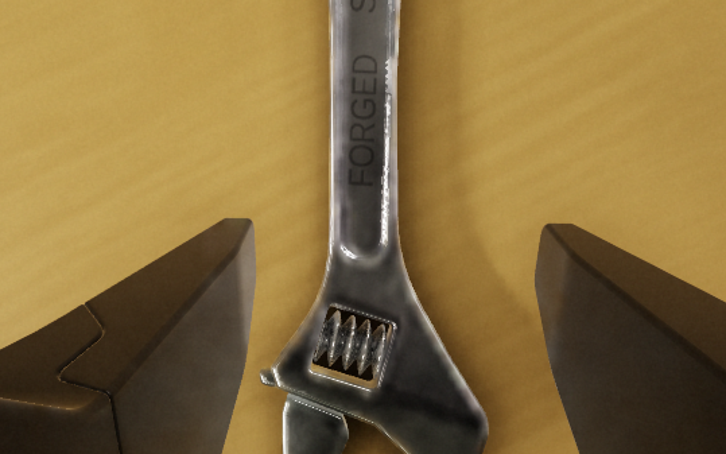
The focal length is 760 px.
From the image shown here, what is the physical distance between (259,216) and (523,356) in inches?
2.32

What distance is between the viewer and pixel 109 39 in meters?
0.149

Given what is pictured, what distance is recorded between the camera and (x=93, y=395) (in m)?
0.058

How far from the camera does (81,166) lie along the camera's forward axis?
148mm

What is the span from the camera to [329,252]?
0.141 meters

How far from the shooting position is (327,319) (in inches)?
5.85

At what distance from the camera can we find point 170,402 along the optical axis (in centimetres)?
7.3

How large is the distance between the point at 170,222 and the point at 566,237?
0.264 ft

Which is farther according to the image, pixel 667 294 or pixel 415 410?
pixel 415 410

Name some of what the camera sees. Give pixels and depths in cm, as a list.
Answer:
- silver spanner [416,367]: 13.9 cm

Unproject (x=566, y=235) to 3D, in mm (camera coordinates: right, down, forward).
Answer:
(27, 1, 101)

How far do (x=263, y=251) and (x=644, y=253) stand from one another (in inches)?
2.98

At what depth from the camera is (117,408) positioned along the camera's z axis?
0.198 ft

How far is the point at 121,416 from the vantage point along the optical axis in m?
0.061

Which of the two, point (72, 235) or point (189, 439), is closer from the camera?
point (189, 439)

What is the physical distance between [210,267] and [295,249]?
63 millimetres

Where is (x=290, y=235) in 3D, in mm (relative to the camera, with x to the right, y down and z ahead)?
(-14, 2, 149)
